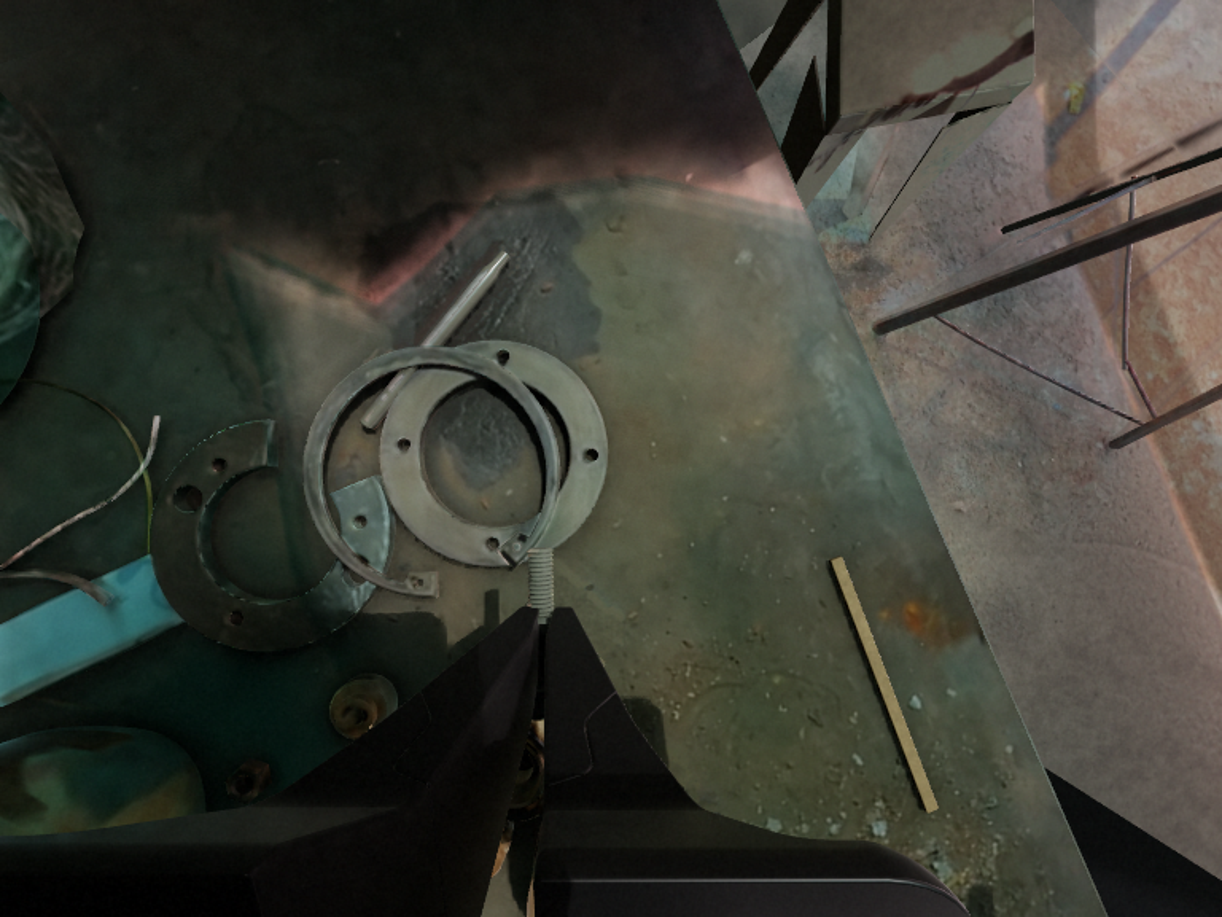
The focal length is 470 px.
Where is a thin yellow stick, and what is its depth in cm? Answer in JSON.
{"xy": [917, 769], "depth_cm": 17.6}
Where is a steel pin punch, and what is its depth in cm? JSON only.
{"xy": [489, 276], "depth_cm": 17.2}
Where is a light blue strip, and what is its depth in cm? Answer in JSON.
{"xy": [59, 629], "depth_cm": 16.4}
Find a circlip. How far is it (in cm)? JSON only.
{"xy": [513, 387], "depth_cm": 16.8}
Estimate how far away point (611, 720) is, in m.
0.063
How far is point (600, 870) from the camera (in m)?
0.030
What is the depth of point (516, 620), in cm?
9.4
